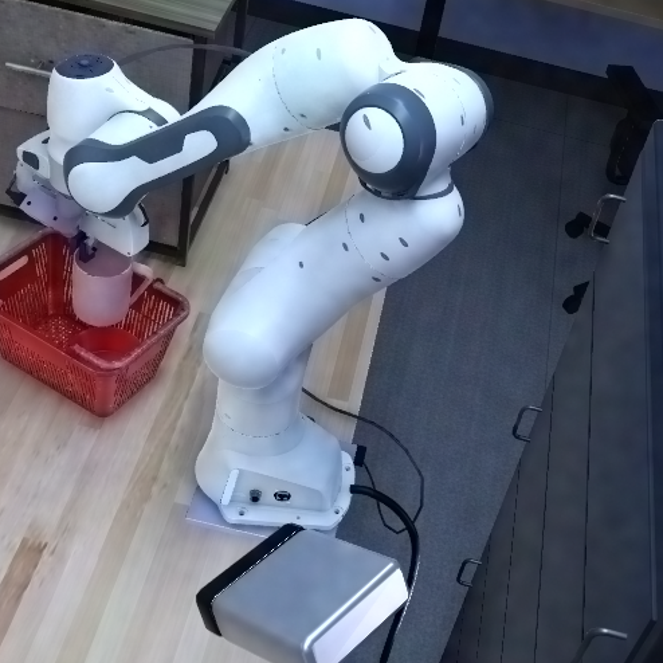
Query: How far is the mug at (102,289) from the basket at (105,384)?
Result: 0.14 m
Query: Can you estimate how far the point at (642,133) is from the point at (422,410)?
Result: 1.01 m
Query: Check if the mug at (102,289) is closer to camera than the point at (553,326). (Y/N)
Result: Y
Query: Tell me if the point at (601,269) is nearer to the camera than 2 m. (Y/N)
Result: Y
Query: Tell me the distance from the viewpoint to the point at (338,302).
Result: 1.28 m
